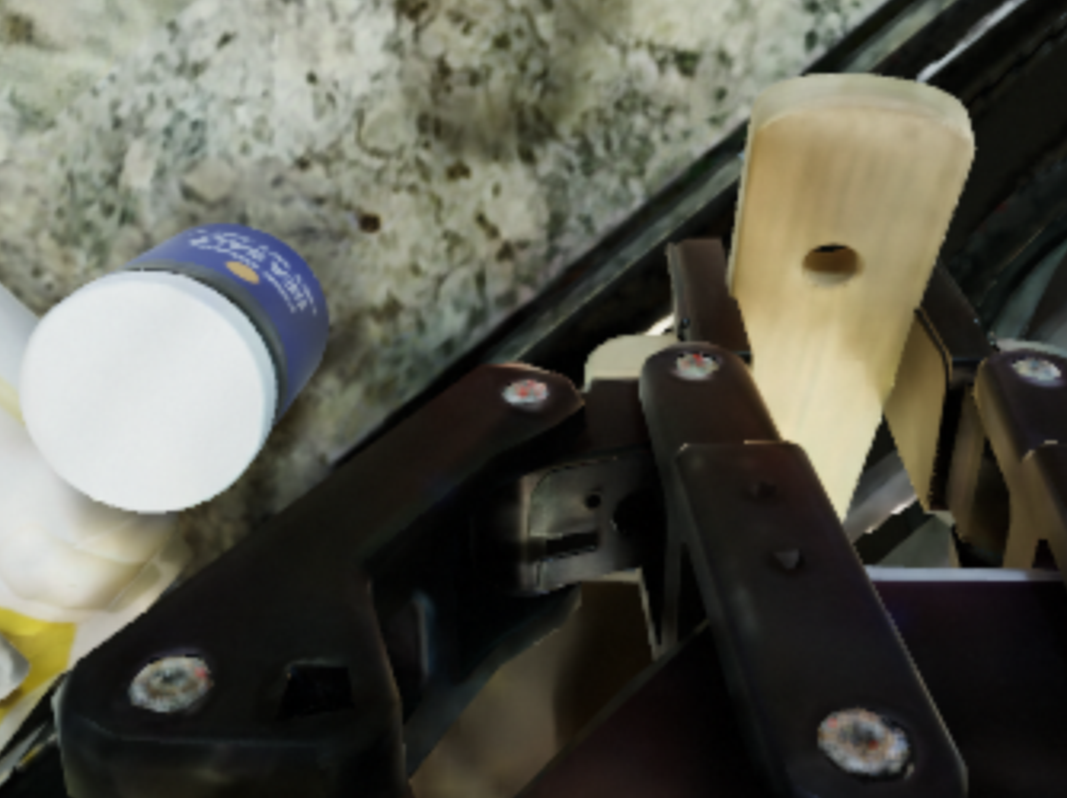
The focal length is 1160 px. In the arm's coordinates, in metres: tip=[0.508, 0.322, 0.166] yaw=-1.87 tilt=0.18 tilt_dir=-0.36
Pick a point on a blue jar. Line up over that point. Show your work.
Blue jar: pixel (292, 314)
Where the gripper would land: (677, 139)
Error right in the picture ~ -0.117 m
Error up in the picture ~ -0.050 m
Picture right, in the arm's axes = (cos(yaw), sin(yaw)) = (cos(-1.87), sin(-1.87)) = (-0.295, -0.956)
Picture up, in the arm's axes = (-sin(yaw), cos(yaw)) = (0.956, -0.295)
Move = error right * picture right + error up * picture up = -0.117 * (-0.295, -0.956) + (-0.050) * (0.956, -0.295) = (-0.013, 0.127) m
New position = tip + move = (0.508, 0.322) + (-0.013, 0.127) = (0.495, 0.449) m
Distance to move = sqrt((-0.013)**2 + 0.127**2) = 0.128 m
Already lined up (within 0.02 m)? 0.128 >= 0.02, so no
